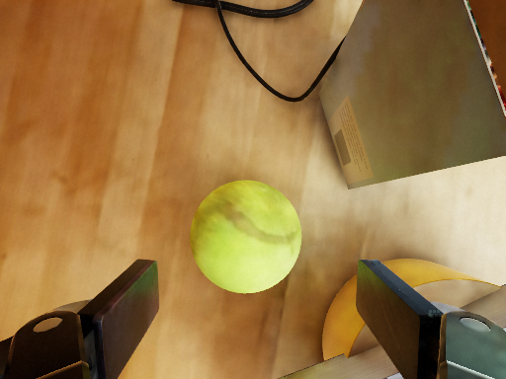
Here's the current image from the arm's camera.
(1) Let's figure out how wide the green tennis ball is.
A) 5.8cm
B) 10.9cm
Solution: A) 5.8cm
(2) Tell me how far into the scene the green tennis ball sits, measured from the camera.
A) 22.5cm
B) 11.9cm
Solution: B) 11.9cm
